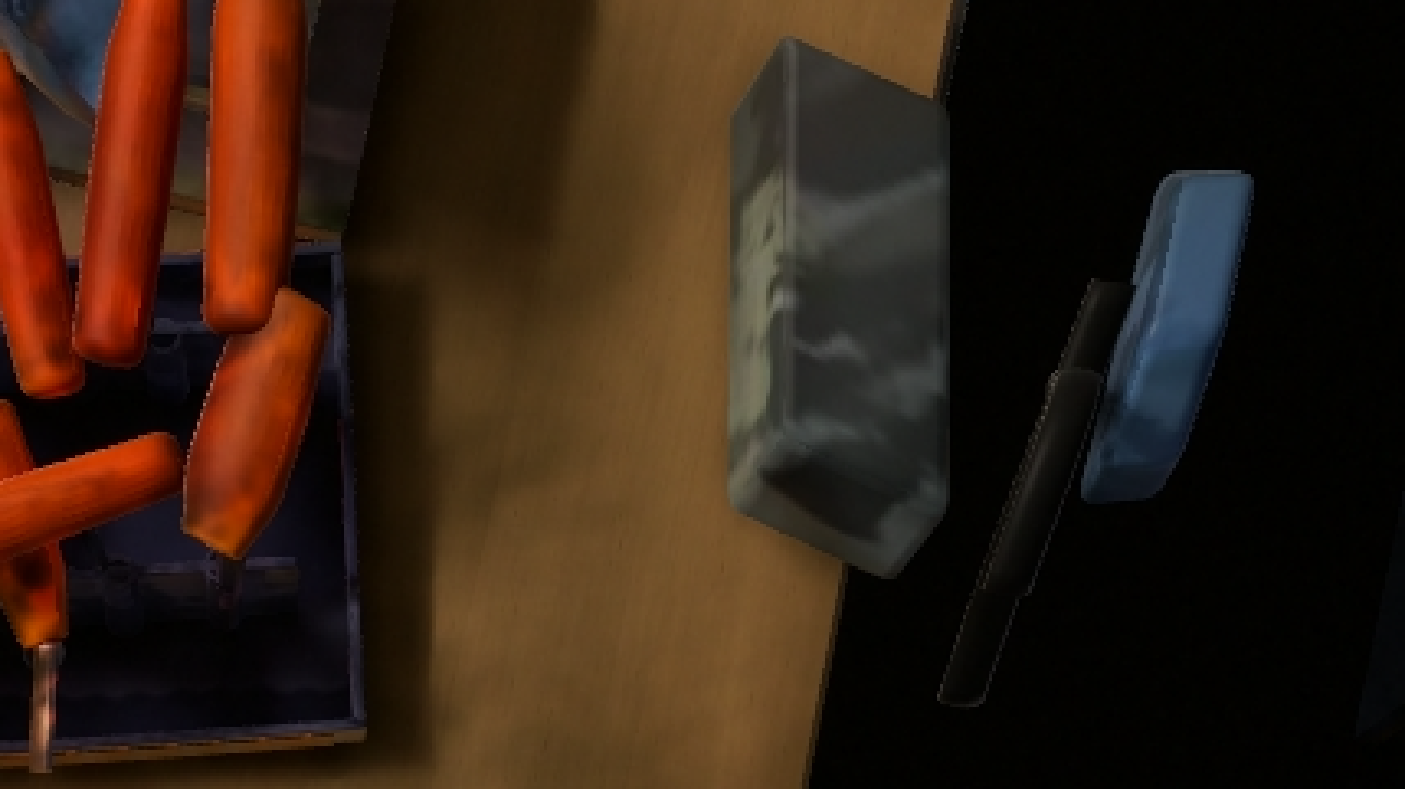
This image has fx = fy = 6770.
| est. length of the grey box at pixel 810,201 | 0.13 metres. |
